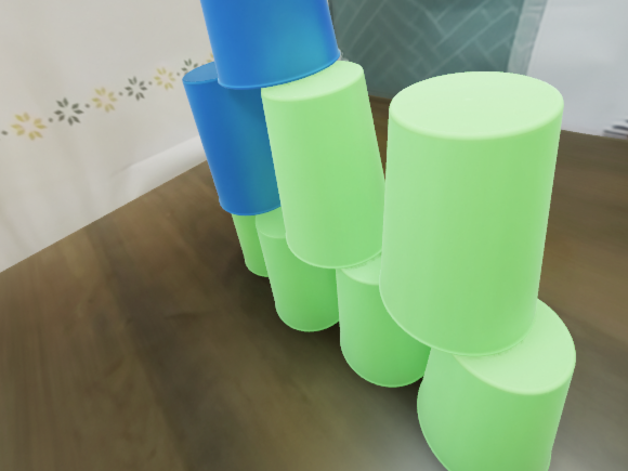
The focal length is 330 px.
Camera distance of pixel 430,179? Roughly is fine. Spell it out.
nine centimetres
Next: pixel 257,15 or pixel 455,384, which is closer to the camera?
pixel 257,15
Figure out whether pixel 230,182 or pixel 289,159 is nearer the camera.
pixel 289,159
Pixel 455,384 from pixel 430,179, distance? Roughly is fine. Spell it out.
nine centimetres
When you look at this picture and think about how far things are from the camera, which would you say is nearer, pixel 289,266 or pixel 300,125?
pixel 300,125
